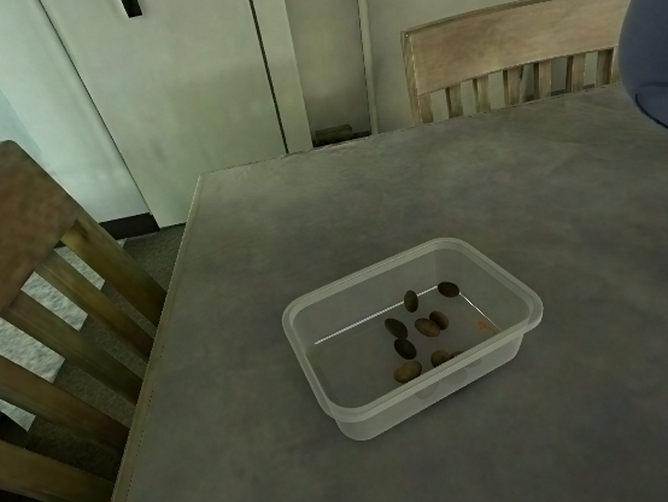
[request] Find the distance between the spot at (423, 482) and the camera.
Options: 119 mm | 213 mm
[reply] 213 mm
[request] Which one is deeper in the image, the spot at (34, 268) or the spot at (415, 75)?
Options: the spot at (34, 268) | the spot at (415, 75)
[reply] the spot at (415, 75)
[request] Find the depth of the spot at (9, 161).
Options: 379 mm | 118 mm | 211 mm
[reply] 379 mm
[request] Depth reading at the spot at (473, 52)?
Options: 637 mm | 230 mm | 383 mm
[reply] 637 mm
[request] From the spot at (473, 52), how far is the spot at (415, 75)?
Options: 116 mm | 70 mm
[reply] 116 mm
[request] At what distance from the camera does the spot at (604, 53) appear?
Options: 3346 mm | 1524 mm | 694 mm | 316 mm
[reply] 694 mm
